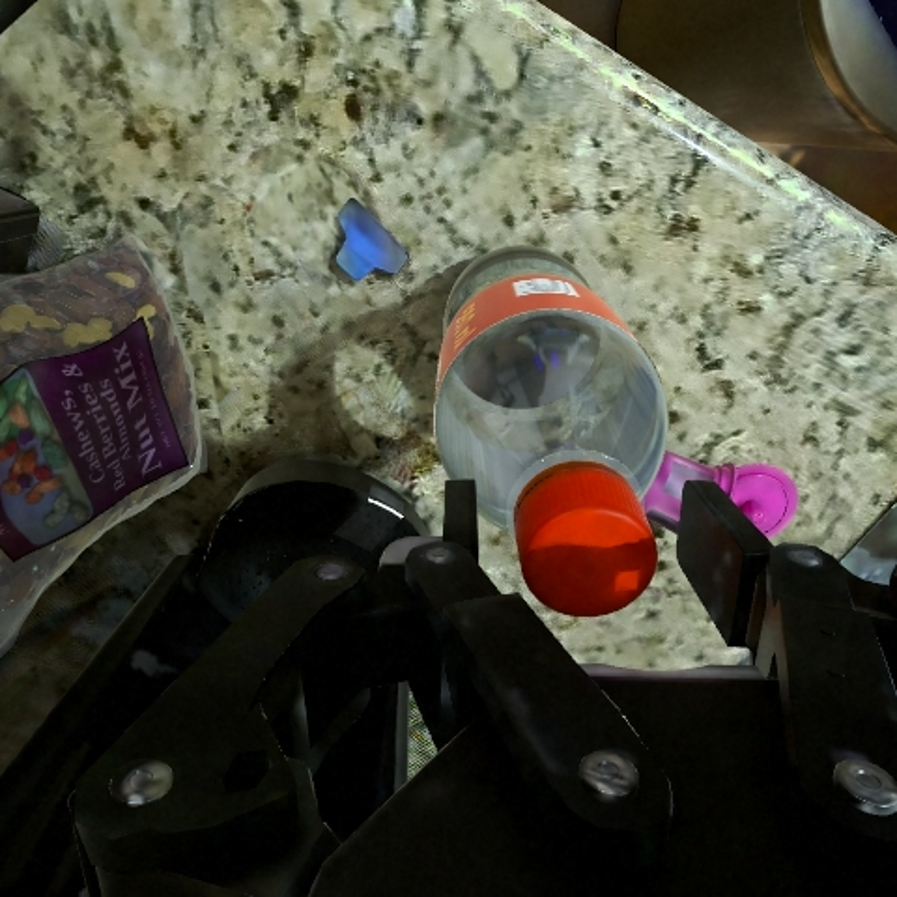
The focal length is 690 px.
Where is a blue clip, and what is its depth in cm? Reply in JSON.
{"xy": [374, 238], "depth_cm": 32.6}
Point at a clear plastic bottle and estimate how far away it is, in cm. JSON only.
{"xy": [511, 412], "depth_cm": 17.8}
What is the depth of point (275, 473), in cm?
36.5
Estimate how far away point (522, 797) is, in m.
0.075
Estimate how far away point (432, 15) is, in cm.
29.3
